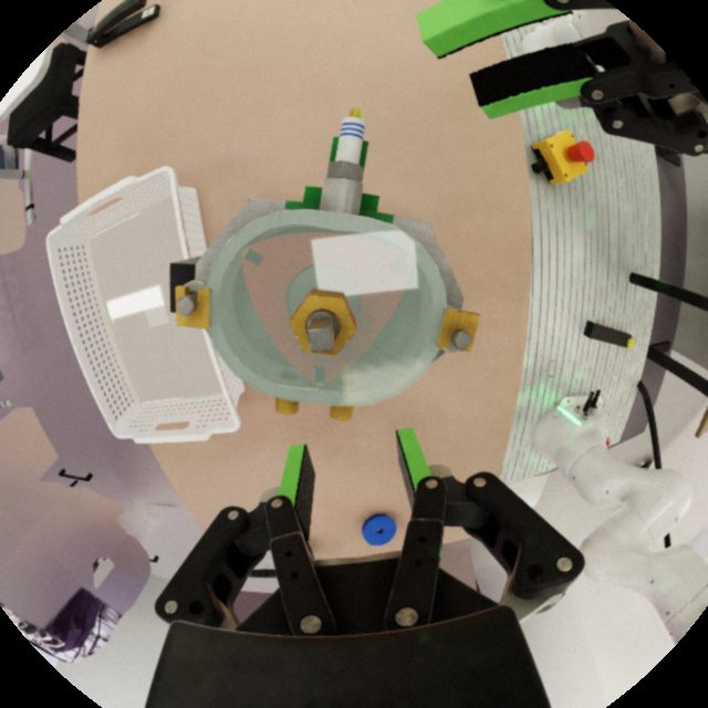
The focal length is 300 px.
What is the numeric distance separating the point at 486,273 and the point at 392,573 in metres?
0.34

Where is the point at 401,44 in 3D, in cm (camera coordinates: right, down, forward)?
(5.6, -36.9, 21.6)

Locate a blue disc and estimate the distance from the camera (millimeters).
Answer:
(385, 537), 476 millimeters

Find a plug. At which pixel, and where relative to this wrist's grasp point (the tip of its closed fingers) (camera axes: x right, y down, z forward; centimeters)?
[346,149], offset (-0.3, -15.2, -3.5)

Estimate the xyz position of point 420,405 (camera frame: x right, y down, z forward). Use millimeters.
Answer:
(93, 71, 403)

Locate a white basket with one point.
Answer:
[123,289]

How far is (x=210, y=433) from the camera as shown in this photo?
31.4cm

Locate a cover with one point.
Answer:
(261, 342)

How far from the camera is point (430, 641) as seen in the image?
2.5 cm

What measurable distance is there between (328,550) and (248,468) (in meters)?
0.28

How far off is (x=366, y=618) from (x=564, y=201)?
2.054 ft

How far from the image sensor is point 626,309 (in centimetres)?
49.1

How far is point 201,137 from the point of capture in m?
0.25

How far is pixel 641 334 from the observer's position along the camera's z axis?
1.702 feet

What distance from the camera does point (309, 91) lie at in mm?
242

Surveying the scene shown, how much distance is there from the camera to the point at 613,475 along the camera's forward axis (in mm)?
373

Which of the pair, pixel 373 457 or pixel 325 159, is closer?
pixel 325 159

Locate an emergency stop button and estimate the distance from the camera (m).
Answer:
[571,154], 0.308 m

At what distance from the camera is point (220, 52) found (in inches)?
8.06

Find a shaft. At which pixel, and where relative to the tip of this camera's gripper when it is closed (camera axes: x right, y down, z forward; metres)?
(319, 329), offset (-0.013, -0.063, -0.045)

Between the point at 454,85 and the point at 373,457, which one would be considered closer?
the point at 454,85

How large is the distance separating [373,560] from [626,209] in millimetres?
768

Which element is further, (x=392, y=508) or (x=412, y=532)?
(x=392, y=508)
